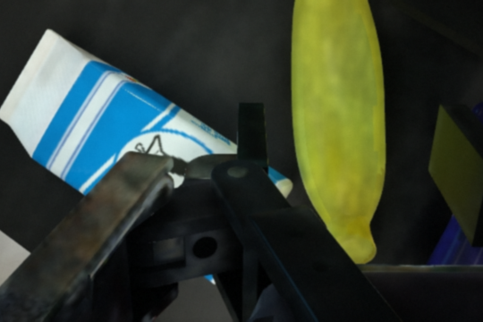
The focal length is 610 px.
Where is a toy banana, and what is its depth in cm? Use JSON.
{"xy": [337, 167], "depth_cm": 19.5}
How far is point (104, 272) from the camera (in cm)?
9.8
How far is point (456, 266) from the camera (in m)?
0.104
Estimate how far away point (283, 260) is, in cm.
9.4
